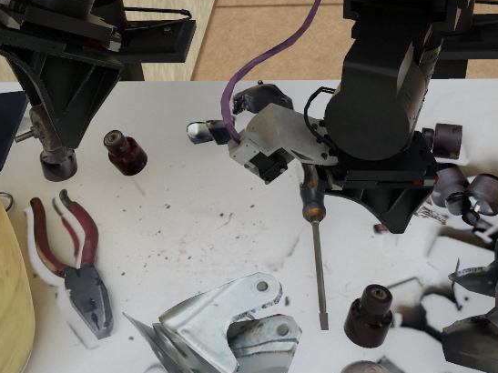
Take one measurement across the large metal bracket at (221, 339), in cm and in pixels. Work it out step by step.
Real span: about 10.7 cm
Opposite edges: (157, 359), (294, 318)
Span in the image = sqrt((294 - 157)^2 + (359 - 318)^2) = 143 px
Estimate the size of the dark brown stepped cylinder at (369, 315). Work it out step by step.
Real span: about 5.0 cm
Opposite edges: (358, 345), (382, 285)
Span in the image = sqrt((382 - 358)^2 + (345 - 285)^2) = 65 px
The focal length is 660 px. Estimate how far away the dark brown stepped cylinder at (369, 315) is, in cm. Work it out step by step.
Distance = focal length * real span / span in the image = 660 * 5.0 / 65 = 50.8 cm
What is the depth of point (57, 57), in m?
0.464
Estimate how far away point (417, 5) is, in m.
0.459
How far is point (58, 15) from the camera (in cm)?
43.8
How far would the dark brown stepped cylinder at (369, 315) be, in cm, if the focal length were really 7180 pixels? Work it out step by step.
Distance = focal length * real span / span in the image = 7180 * 5.0 / 65 = 552.3 cm
